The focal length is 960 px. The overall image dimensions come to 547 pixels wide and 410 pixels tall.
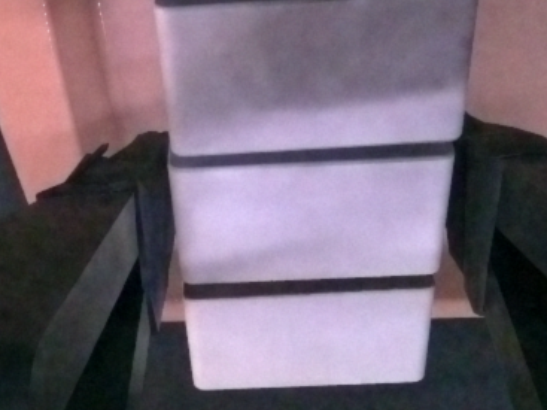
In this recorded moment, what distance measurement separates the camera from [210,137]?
0.12m

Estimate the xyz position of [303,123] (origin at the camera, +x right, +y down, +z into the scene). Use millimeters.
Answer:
(4, -10, 117)

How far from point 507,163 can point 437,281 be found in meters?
0.09

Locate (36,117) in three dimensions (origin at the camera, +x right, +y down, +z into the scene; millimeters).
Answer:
(-44, -16, 175)

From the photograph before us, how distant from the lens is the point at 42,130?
0.18 m

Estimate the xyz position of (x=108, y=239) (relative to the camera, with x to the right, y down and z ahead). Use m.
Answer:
(-0.018, 0.004, 0.102)

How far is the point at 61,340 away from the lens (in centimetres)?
8.2

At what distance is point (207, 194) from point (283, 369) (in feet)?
0.12

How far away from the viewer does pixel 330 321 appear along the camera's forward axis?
140mm

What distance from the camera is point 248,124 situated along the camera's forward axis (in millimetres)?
117

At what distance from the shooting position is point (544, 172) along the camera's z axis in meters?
0.12

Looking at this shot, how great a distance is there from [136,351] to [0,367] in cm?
4.9

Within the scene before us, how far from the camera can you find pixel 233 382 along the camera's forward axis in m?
0.15

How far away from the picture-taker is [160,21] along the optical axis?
0.356 ft

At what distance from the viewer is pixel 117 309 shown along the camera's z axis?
124mm
